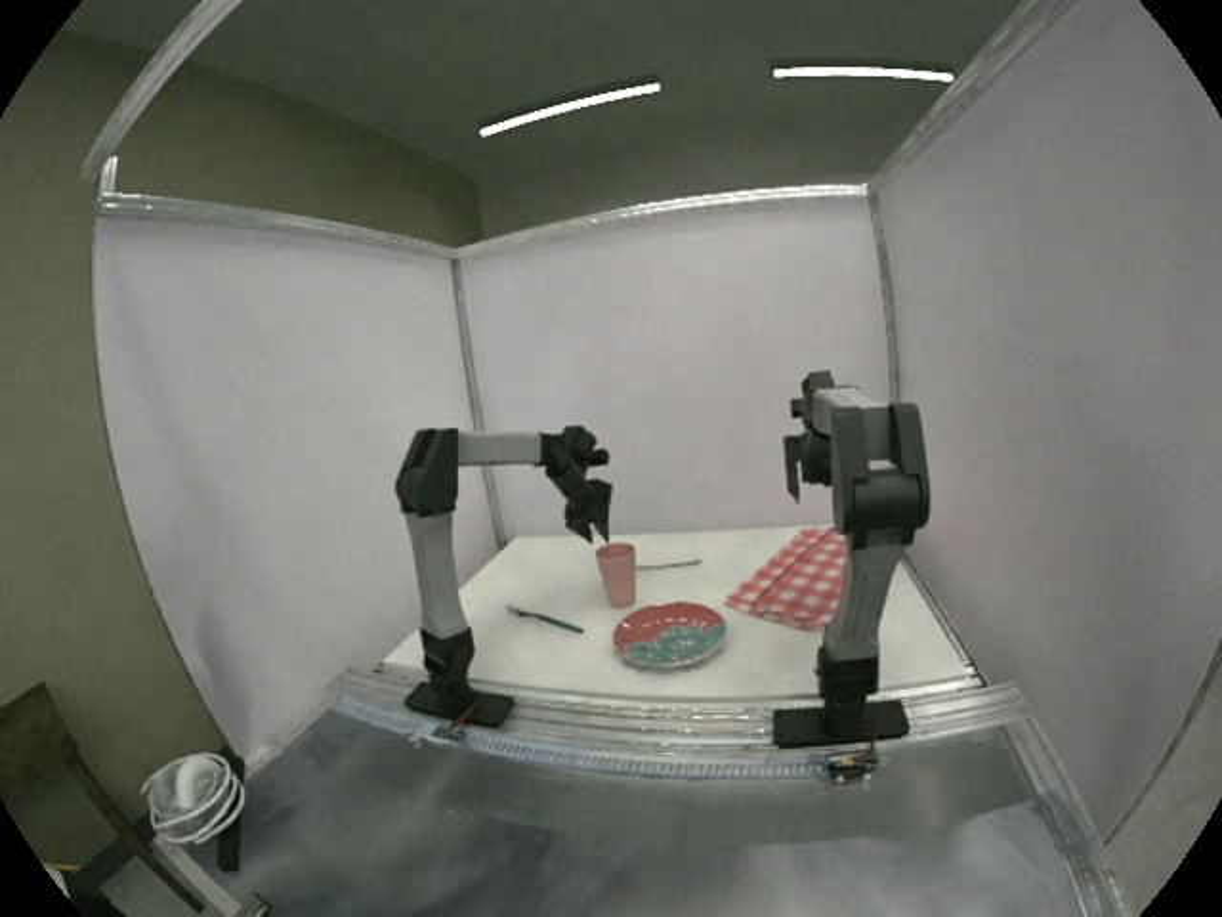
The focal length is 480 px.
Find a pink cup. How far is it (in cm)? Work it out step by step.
Pixel: (613, 564)
Edge pixels: (615, 542), (615, 607)
Size in the image = 607 - 542 = 65 px
Actual size ≈ 14.3 cm
Depth = focal length × actual size / size in the image = 480 × 14.3 / 65 = 105.6 cm
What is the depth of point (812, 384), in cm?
70.0
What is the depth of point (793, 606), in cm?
89.4
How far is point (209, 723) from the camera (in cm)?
122.4
